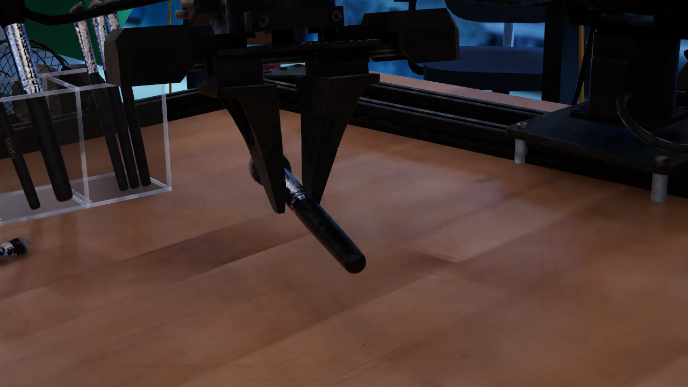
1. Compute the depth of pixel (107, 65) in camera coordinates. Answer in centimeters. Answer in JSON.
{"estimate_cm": 53.1}
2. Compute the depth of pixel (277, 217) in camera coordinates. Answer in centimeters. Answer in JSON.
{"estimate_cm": 64.9}
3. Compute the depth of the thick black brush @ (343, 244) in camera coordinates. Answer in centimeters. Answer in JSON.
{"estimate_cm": 48.4}
